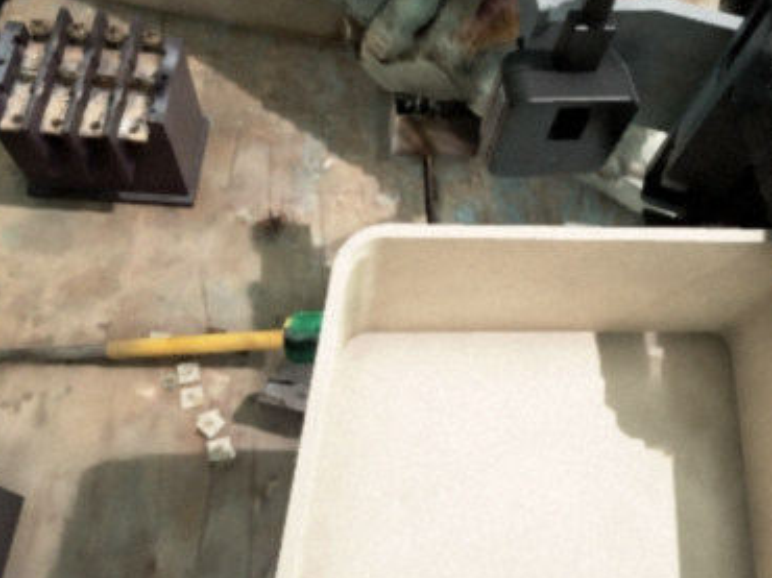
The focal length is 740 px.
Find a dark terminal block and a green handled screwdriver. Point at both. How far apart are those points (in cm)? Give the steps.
Dark terminal block: at (109, 145), depth: about 32.7 cm
Green handled screwdriver: at (303, 347), depth: about 32.4 cm
Difference in the image plane: about 12.4 cm
Depth difference = 32.7 - 32.4 = 0.3 cm
Straight-line distance = sqrt(difference in the image plane^2 + depth difference^2) = sqrt(12.4^2 + 0.3^2) = 12.4 cm
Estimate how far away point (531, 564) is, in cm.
18.8
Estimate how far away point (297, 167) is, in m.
0.412
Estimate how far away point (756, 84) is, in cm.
18.6
